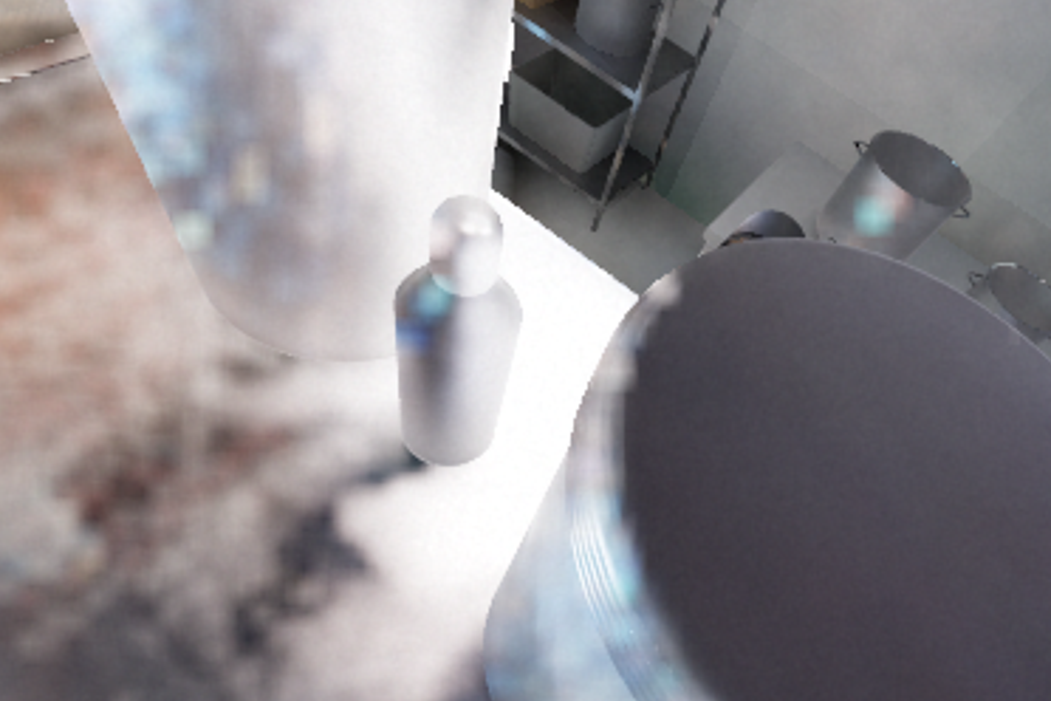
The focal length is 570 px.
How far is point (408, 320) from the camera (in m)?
0.160
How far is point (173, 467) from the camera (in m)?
0.202
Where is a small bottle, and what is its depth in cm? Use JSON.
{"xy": [442, 363], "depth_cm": 16.3}
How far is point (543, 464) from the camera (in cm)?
23.8
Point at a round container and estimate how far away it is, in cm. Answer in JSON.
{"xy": [820, 566], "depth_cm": 6.6}
